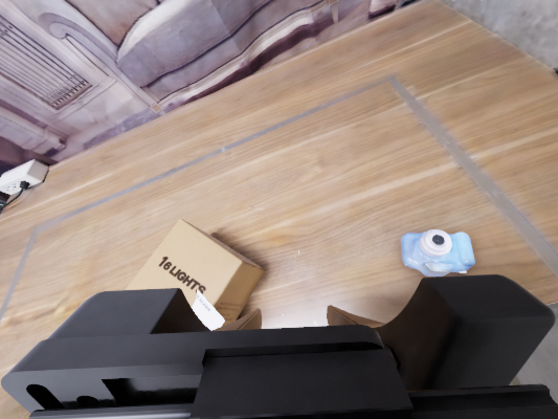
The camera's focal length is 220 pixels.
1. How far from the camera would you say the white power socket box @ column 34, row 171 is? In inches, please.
About 30.2 inches
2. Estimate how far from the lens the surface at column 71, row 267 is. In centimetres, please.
About 54.5 centimetres
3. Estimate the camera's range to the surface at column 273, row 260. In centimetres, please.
About 38.4 centimetres
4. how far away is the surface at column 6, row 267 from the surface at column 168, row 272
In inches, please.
About 25.2 inches
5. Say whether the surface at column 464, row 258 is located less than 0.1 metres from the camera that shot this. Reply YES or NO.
NO
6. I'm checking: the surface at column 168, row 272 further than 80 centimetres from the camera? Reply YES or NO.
NO
